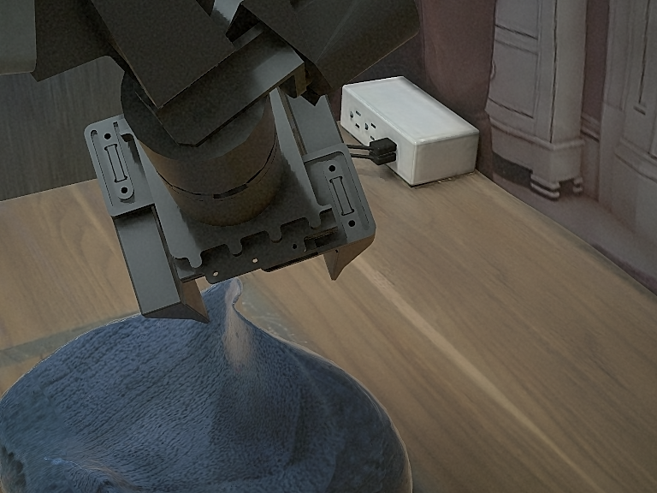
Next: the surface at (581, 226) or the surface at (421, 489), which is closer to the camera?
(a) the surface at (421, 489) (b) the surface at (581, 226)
a
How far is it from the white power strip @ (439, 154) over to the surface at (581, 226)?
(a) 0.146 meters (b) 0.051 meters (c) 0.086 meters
a
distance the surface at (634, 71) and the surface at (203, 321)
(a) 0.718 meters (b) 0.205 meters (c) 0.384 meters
c
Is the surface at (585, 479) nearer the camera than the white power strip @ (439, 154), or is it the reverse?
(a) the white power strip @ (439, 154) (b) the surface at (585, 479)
b
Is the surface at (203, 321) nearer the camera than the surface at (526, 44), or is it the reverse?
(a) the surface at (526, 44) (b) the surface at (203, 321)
b
